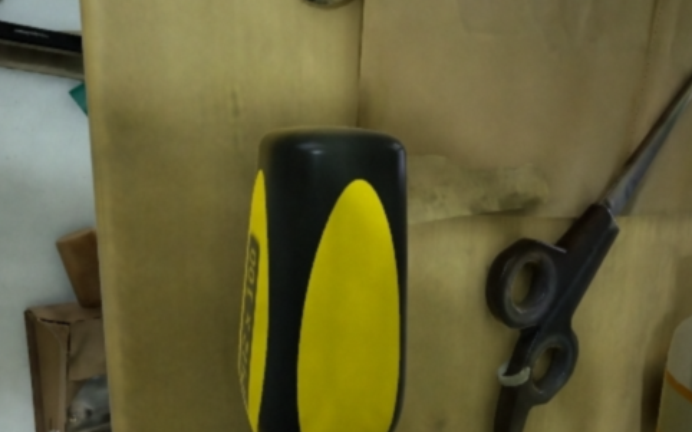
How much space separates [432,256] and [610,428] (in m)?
0.144

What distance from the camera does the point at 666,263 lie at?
0.680 feet

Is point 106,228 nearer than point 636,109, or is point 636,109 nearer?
point 106,228

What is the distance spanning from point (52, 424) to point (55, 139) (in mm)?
176

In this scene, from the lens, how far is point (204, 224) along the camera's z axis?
85 millimetres

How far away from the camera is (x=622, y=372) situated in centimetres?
20.2

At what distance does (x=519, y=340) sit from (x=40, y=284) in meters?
0.255

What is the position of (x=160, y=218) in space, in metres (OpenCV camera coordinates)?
(-0.039, 0.000, 0.079)

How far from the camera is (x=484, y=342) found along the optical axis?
0.146m

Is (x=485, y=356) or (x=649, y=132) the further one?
(x=649, y=132)

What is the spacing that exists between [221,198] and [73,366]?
0.184m

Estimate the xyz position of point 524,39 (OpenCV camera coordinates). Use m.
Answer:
(0.050, -0.052, 0.126)

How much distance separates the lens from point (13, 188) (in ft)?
0.679

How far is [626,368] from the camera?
8.03 inches

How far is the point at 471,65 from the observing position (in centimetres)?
11.6

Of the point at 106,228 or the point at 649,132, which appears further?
the point at 649,132

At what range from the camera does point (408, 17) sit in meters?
0.101

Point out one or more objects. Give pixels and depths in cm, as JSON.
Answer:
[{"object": "black scissors", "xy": [550, 283], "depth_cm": 14.8}]
